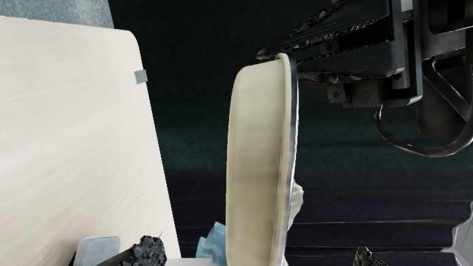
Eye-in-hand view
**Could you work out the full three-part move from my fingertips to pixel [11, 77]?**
226 mm to the left, then 53 mm up, then 152 mm forward

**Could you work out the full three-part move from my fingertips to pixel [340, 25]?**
45 mm to the right, then 88 mm up, then 97 mm forward

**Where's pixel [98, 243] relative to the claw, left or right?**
left

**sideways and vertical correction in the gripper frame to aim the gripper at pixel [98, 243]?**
187 mm to the left, then 128 mm down

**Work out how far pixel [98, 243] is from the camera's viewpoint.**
approx. 296 mm

